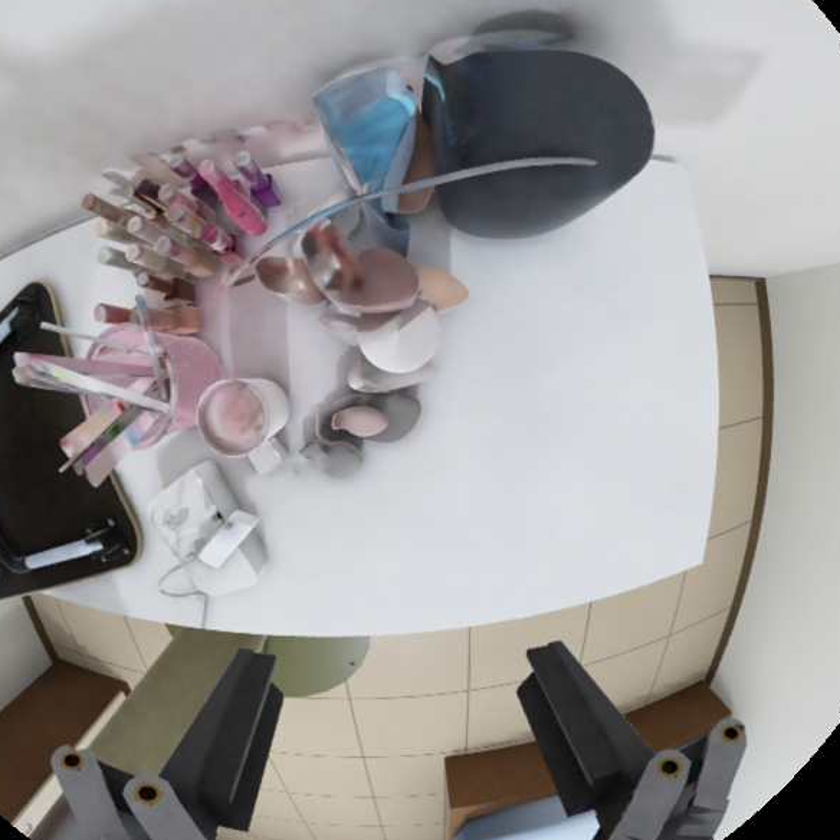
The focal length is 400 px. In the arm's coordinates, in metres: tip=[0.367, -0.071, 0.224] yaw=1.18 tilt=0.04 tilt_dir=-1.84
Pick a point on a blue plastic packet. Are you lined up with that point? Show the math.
Blue plastic packet: at (384, 108)
Spot straight below the gripper: (396, 478)
Error right in the picture ≈ -0.006 m
Error up in the picture ≈ 0.249 m
Picture right, in the arm's axes = (cos(yaw), sin(yaw)) = (cos(1.18), sin(1.18)) = (0.381, 0.925)
Picture up, in the arm's axes = (-sin(yaw), cos(yaw)) = (-0.925, 0.381)
Move = error right × picture right + error up × picture up = -0.006 × (0.381, 0.925) + 0.249 × (-0.925, 0.381) = (-0.233, 0.089) m
Target = tip + move = (0.367, -0.071) + (-0.233, 0.089) = (0.134, 0.018) m
Length of the move = √((-0.233)² + 0.089²) = 0.249 m
Lined up (within 0.02 m)? 0.249 ≥ 0.02, so no
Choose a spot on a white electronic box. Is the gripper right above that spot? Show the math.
White electronic box: at (202, 508)
Spot straight below the gripper: (396, 478)
Error right in the picture ≈ -0.162 m
Error up in the picture ≈ -0.022 m
Picture right, in the arm's axes = (cos(yaw), sin(yaw)) = (cos(1.18), sin(1.18)) = (0.381, 0.925)
Picture up, in the arm's axes = (-sin(yaw), cos(yaw)) = (-0.925, 0.381)
Move = error right × picture right + error up × picture up = -0.162 × (0.381, 0.925) + (-0.022) × (-0.925, 0.381) = (-0.041, -0.158) m
Target = tip + move = (0.367, -0.071) + (-0.041, -0.158) = (0.326, -0.229) m
Length of the move = √((-0.041)² + (-0.158)²) = 0.163 m
Lined up (within 0.02 m)? 0.163 ≥ 0.02, so no
